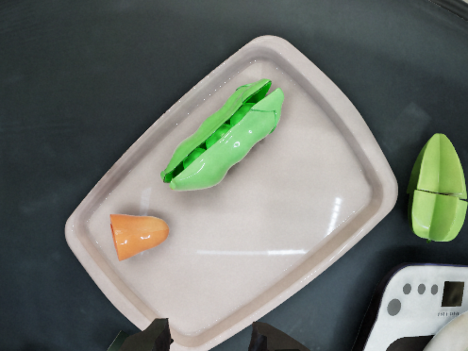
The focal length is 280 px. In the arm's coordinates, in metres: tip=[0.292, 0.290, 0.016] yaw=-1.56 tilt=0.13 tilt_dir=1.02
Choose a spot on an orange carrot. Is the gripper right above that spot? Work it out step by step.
Orange carrot: at (124, 228)
Spot straight below the gripper: (223, 253)
Error right in the picture ≈ -0.063 m
Error up in the picture ≈ 0.023 m
Picture right, in the arm's axes = (cos(yaw), sin(yaw)) = (cos(-1.56), sin(-1.56)) = (0.011, -1.000)
Picture up, in the arm's axes = (-sin(yaw), cos(yaw)) = (1.000, 0.011)
Move = error right × picture right + error up × picture up = -0.063 × (0.011, -1.000) + 0.023 × (1.000, 0.011) = (0.022, 0.063) m
New position = tip + move = (0.292, 0.290) + (0.022, 0.063) = (0.314, 0.353) m
Distance to move = √(0.022² + 0.063²) = 0.067 m
Lined up (within 0.02 m)? 0.067 ≥ 0.02, so no
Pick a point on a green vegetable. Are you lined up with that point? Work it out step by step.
Green vegetable: at (219, 151)
Spot straight below the gripper: (223, 253)
Error right in the picture ≈ -0.002 m
Error up in the picture ≈ 0.070 m
Picture right, in the arm's axes = (cos(yaw), sin(yaw)) = (cos(-1.56), sin(-1.56)) = (0.011, -1.000)
Picture up, in the arm's axes = (-sin(yaw), cos(yaw)) = (1.000, 0.011)
Move = error right × picture right + error up × picture up = -0.002 × (0.011, -1.000) + 0.070 × (1.000, 0.011) = (0.070, 0.003) m
New position = tip + move = (0.292, 0.290) + (0.070, 0.003) = (0.362, 0.293) m
Distance to move = √(0.070² + 0.003²) = 0.070 m
Lined up (within 0.02 m)? 0.070 ≥ 0.02, so no
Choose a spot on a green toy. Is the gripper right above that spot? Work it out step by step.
Green toy: at (433, 215)
Spot straight below the gripper: (223, 253)
Error right in the picture ≈ 0.141 m
Error up in the picture ≈ 0.037 m
Picture right, in the arm's axes = (cos(yaw), sin(yaw)) = (cos(-1.56), sin(-1.56)) = (0.011, -1.000)
Picture up, in the arm's axes = (-sin(yaw), cos(yaw)) = (1.000, 0.011)
Move = error right × picture right + error up × picture up = 0.141 × (0.011, -1.000) + 0.037 × (1.000, 0.011) = (0.039, -0.141) m
New position = tip + move = (0.292, 0.290) + (0.039, -0.141) = (0.331, 0.149) m
Distance to move = √(0.039² + (-0.141)²) = 0.146 m
Lined up (within 0.02 m)? 0.146 ≥ 0.02, so no
